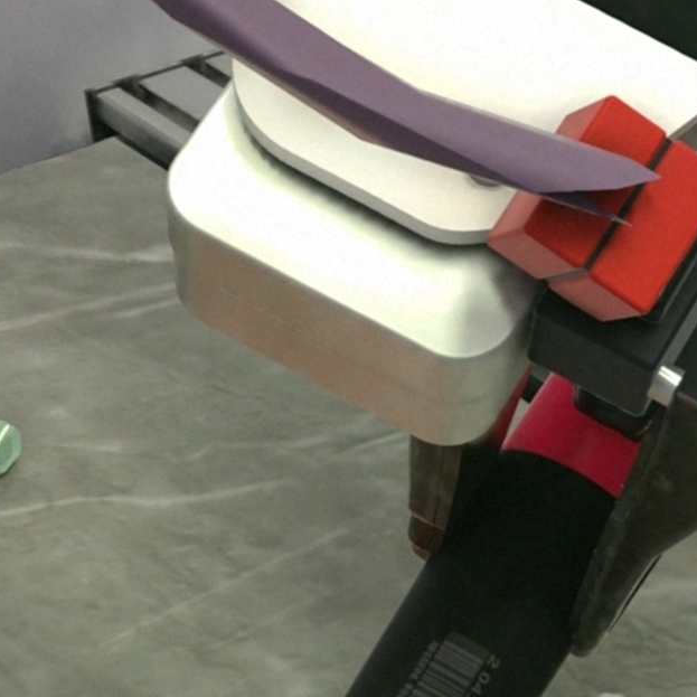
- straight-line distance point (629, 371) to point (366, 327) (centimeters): 2.8
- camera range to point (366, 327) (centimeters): 30.2
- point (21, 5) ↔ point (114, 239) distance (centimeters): 15.4
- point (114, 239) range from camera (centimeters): 99.1
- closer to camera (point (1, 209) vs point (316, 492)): point (316, 492)
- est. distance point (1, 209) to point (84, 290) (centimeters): 8.2
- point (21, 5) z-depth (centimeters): 110.2
